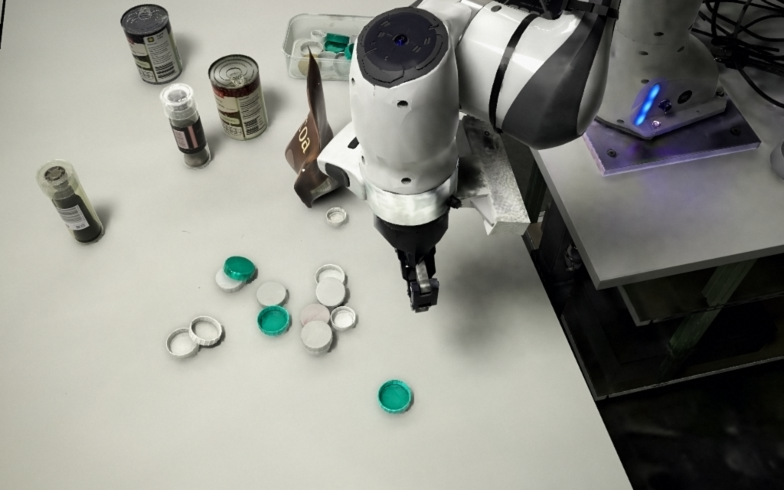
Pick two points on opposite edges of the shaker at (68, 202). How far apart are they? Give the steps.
True size ~ 4.2 cm
Endpoints: (56, 209), (85, 193)
Apparent size = sqrt((85 - 56)**2 + (209 - 193)**2) = 33 px
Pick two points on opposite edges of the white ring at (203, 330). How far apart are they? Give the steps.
True size ~ 4.2 cm
Endpoints: (188, 330), (221, 330)
Apparent size = 221 - 188 = 33 px
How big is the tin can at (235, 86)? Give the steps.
True size ~ 13.2 cm
Endpoints: (230, 54), (245, 140)
Apparent size = sqrt((245 - 230)**2 + (140 - 54)**2) = 87 px
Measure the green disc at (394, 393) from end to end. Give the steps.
True size ~ 4.3 cm
Endpoints: (394, 379), (394, 414)
Apparent size = 414 - 379 = 35 px
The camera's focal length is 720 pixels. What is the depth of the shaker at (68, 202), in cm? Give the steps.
Depth = focal length * true size / apparent size = 720 * 4.2 / 33 = 91.6 cm
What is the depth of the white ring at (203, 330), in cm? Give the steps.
Depth = focal length * true size / apparent size = 720 * 4.2 / 33 = 91.6 cm
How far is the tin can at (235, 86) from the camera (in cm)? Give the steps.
Depth = focal length * true size / apparent size = 720 * 13.2 / 87 = 109.2 cm
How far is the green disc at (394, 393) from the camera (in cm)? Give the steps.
Depth = focal length * true size / apparent size = 720 * 4.3 / 35 = 88.5 cm
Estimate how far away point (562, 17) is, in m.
0.56
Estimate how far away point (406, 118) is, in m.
0.54
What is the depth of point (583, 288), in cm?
157.8
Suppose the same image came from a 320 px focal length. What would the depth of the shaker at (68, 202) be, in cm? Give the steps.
Depth = focal length * true size / apparent size = 320 * 4.2 / 33 = 40.7 cm
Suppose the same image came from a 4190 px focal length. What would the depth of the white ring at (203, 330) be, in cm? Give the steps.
Depth = focal length * true size / apparent size = 4190 * 4.2 / 33 = 533.3 cm
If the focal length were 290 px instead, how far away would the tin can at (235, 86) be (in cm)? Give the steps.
Depth = focal length * true size / apparent size = 290 * 13.2 / 87 = 44.0 cm
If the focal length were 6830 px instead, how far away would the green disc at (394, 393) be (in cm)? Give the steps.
Depth = focal length * true size / apparent size = 6830 * 4.3 / 35 = 839.1 cm
